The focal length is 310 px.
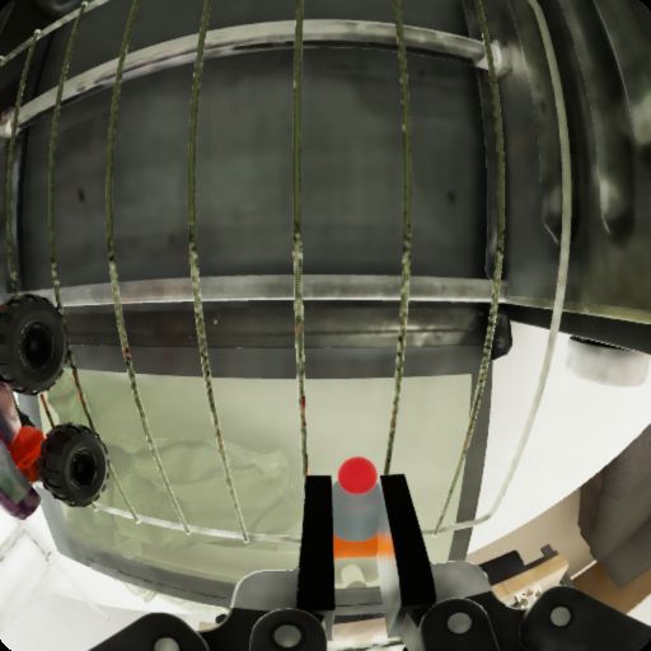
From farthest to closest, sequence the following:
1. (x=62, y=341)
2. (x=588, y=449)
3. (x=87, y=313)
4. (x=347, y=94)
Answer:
(x=588, y=449) > (x=87, y=313) > (x=347, y=94) > (x=62, y=341)

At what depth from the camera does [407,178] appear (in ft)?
0.197

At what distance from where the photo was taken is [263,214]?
0.394 feet

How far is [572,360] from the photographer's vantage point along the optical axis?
0.318 feet

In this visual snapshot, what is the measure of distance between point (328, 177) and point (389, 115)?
0.129 feet

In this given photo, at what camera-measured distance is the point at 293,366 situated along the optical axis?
0.423 feet

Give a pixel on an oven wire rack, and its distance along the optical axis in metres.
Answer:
[219,439], 0.079 metres

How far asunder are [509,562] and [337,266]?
50.1 cm

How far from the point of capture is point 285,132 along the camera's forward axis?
11.1 centimetres

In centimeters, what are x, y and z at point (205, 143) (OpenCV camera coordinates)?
(-5.2, -7.8, 11.1)

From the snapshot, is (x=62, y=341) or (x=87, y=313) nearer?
(x=62, y=341)

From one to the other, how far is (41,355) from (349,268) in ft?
0.375

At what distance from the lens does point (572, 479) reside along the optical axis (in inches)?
7.83

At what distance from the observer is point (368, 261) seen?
12.5 cm

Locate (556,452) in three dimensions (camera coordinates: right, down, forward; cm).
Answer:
(18.5, 10.1, 18.8)

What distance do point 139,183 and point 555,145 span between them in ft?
0.532

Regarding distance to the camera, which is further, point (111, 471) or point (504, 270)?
point (504, 270)

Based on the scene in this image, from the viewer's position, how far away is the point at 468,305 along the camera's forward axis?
5.13 inches
